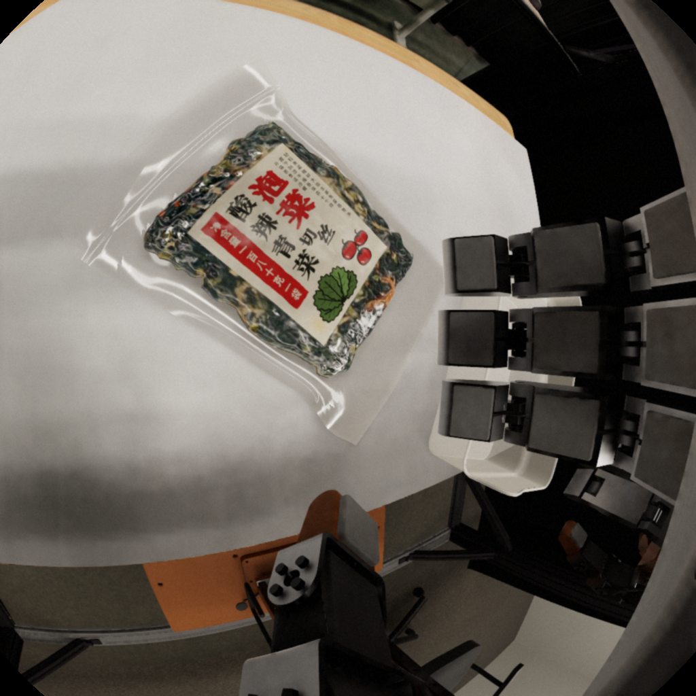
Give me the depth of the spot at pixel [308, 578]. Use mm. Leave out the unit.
71
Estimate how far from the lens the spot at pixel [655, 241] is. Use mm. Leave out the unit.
70
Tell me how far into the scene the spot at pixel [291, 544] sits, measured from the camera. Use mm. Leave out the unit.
591
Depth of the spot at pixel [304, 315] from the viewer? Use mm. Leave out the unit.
212
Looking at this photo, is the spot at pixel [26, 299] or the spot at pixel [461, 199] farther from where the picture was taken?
spot at pixel [461, 199]
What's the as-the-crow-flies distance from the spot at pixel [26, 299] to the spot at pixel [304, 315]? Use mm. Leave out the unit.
194
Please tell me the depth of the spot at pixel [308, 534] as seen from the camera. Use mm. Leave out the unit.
101
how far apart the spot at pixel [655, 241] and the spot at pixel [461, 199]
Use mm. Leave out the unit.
289
